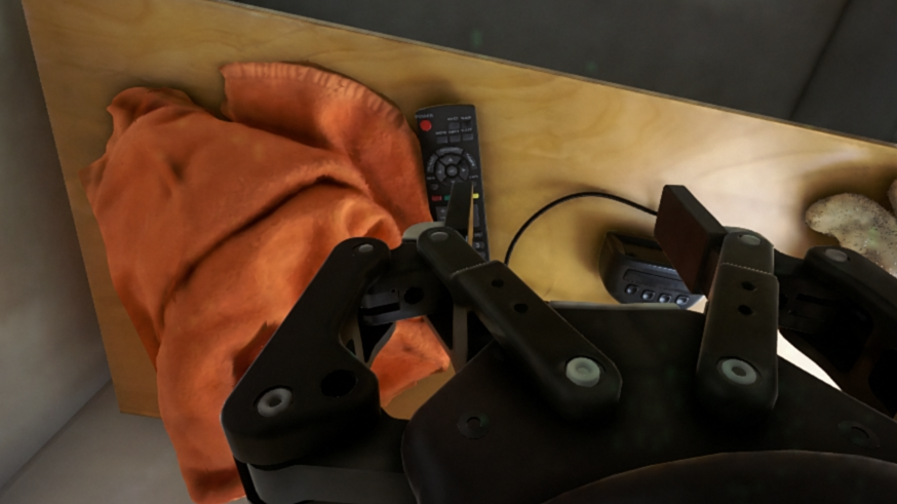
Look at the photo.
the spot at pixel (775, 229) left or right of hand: right
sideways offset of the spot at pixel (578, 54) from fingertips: right 8.3 cm
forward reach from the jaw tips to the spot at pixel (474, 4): 44.3 cm
